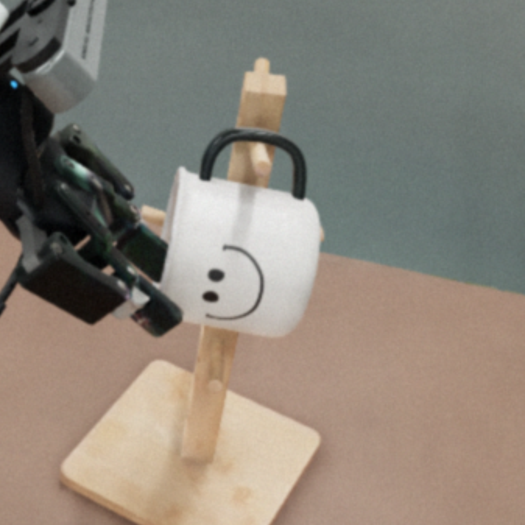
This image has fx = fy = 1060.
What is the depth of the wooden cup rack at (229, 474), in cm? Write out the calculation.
Real span ≈ 16.2 cm
Edges: (124, 392), (291, 495)
Span in the image = √((291 - 124)² + (495 - 392)²) = 196 px
Distance from the camera = focal length · real span / span in the image = 1060 · 16.2 / 196 = 87.6 cm
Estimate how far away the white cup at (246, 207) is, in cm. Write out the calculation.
Real span ≈ 12.0 cm
Edges: (225, 328), (261, 129)
Span in the image = √((261 - 225)² + (328 - 129)²) = 202 px
Distance from the camera = focal length · real span / span in the image = 1060 · 12.0 / 202 = 63.0 cm
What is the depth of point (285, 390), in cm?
92.8
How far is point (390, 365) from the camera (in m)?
0.965
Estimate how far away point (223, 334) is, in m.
0.754
